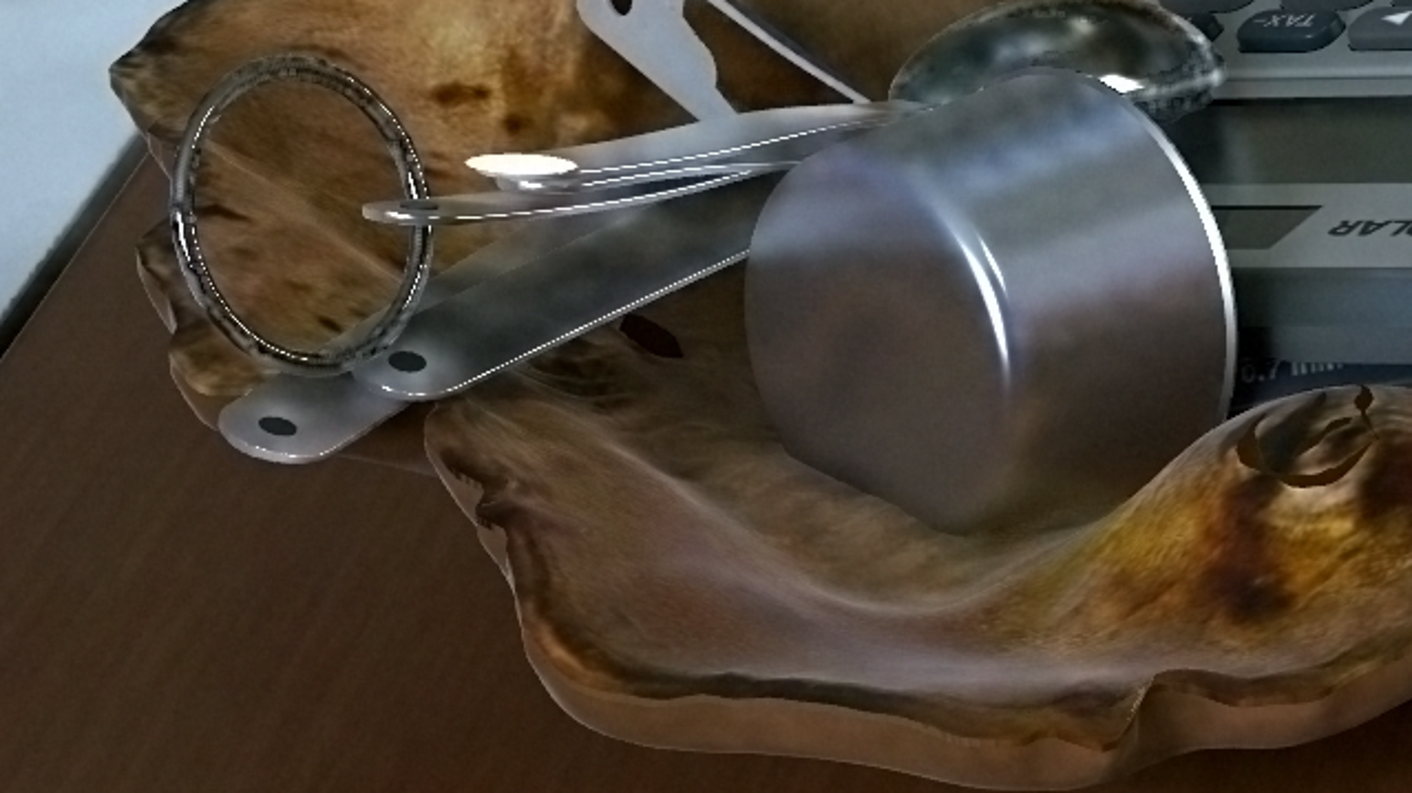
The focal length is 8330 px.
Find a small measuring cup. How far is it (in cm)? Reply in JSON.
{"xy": [982, 336], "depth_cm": 89.6}
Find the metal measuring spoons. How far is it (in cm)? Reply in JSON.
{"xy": [597, 213], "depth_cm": 94.2}
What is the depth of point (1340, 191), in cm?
94.1
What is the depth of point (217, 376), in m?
0.900
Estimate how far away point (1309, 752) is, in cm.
91.8
